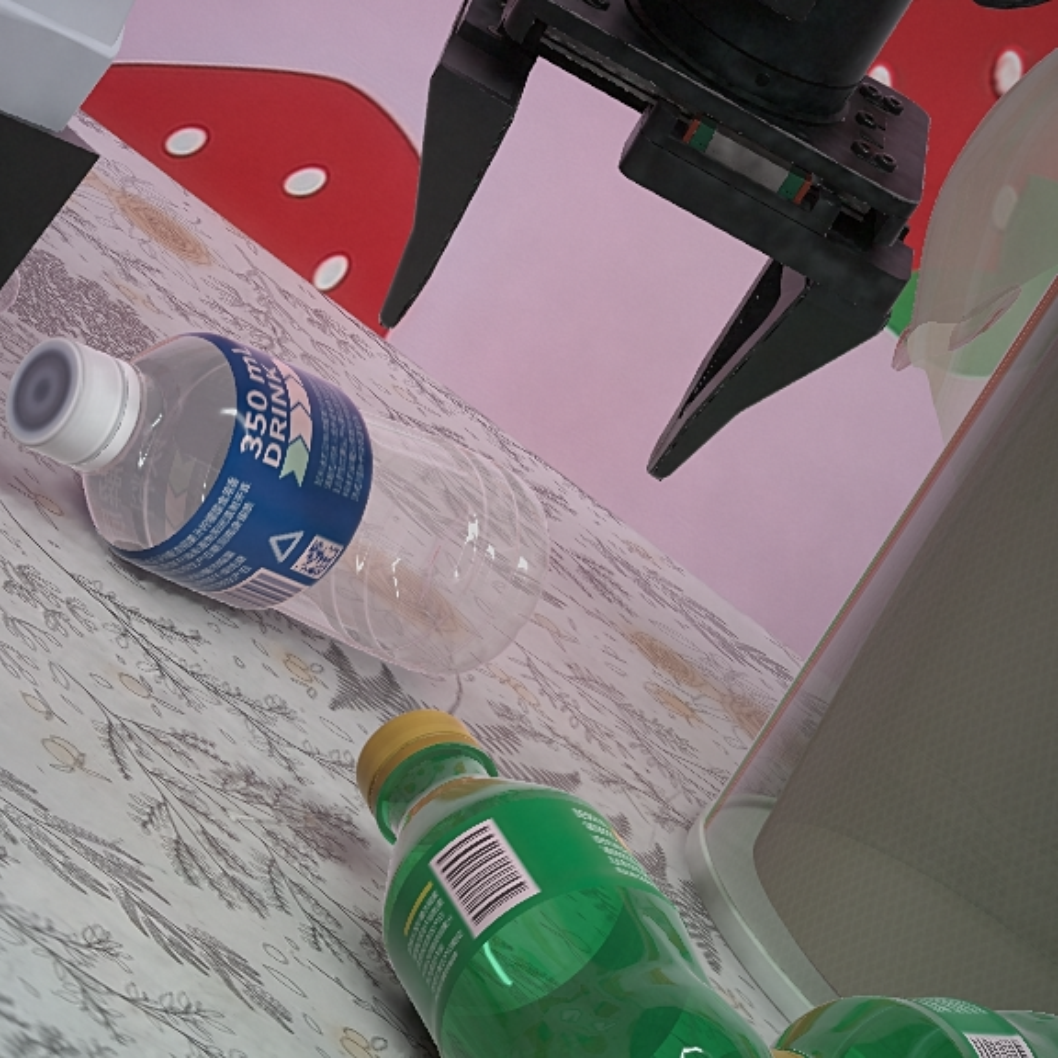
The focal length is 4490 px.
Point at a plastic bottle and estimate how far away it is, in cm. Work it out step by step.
Location: (364, 524)
Opposite edges: (274, 609), (359, 409)
Apparent size = sqrt((359 - 274)^2 + (609 - 409)^2) = 217 px
Real size ≈ 5.7 cm
Distance = focal length * real size / apparent size = 4490 * 5.7 / 217 = 117.9 cm
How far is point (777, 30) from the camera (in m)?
1.002
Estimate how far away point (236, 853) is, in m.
1.043
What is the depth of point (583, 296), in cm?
156.3
